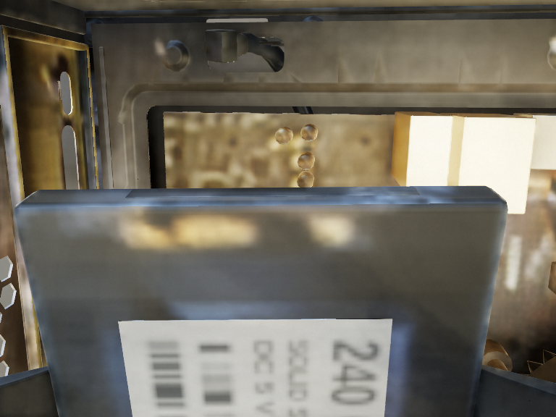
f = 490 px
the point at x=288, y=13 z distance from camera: 17.3cm
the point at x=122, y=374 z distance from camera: 8.1cm
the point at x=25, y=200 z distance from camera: 7.3cm
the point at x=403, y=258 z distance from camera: 7.3cm
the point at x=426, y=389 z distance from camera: 8.2cm
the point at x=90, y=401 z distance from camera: 8.4cm
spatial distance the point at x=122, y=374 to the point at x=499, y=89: 15.2cm
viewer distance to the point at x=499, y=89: 17.1cm
